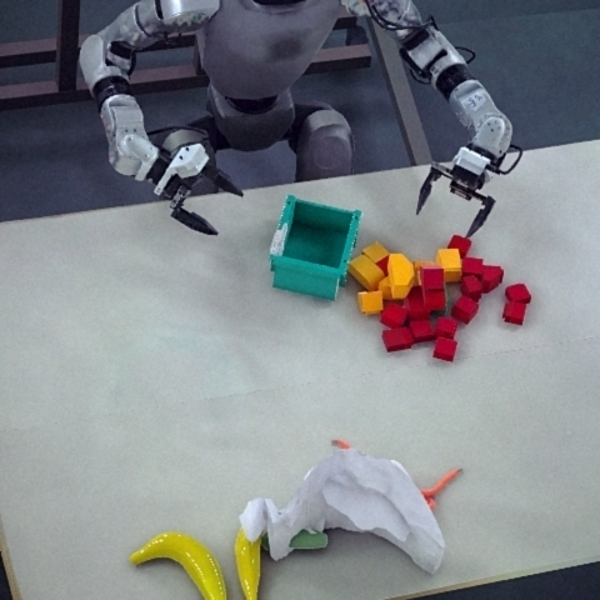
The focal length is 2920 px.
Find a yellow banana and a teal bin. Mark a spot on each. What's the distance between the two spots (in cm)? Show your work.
Yellow banana: at (190, 558), depth ≈ 416.1 cm
Teal bin: at (316, 239), depth ≈ 461.0 cm
Offset in the image plane ≈ 49.3 cm
Depth offset = 461.0 - 416.1 = 44.9 cm
Distance = √(offset in the image plane² + depth offset²) = √(49.3² + 44.9²) = 66.7 cm
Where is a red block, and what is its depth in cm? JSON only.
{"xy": [491, 279], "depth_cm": 456.1}
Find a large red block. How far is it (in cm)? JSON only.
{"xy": [416, 300], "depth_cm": 451.5}
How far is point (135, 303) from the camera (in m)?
4.487
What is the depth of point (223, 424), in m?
4.360
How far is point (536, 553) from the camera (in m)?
4.279
